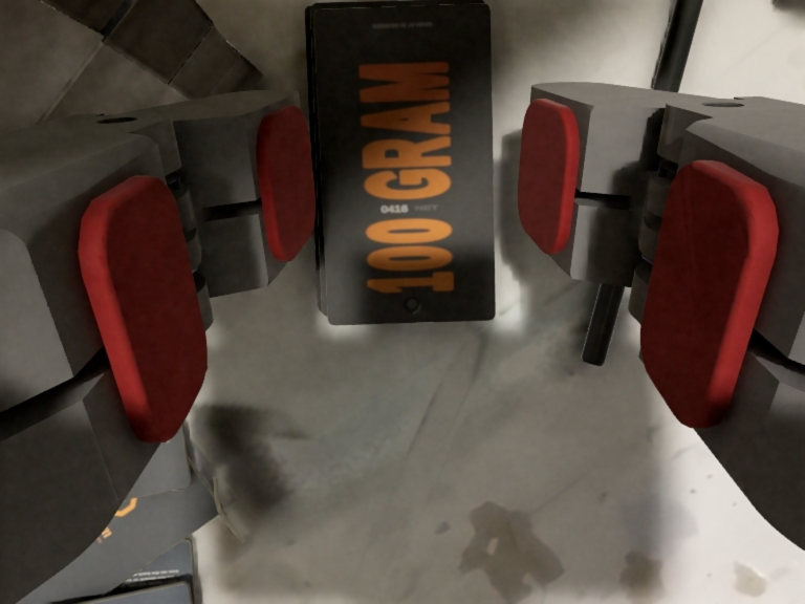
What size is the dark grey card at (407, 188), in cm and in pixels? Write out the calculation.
Physical size ≈ 9.0 cm
Edge pixels: (401, 6), (413, 322)
Size in the image = sqrt((413 - 401)^2 + (322 - 6)^2) = 316 px
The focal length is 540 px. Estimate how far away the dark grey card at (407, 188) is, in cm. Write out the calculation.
Depth = focal length * physical size / size in the image = 540 * 9.0 / 316 = 15.4 cm
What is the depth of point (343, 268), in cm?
15.9
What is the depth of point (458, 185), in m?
0.16
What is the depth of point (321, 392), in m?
0.19
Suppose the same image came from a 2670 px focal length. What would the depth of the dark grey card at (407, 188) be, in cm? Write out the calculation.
Depth = focal length * physical size / size in the image = 2670 * 9.0 / 316 = 76.0 cm
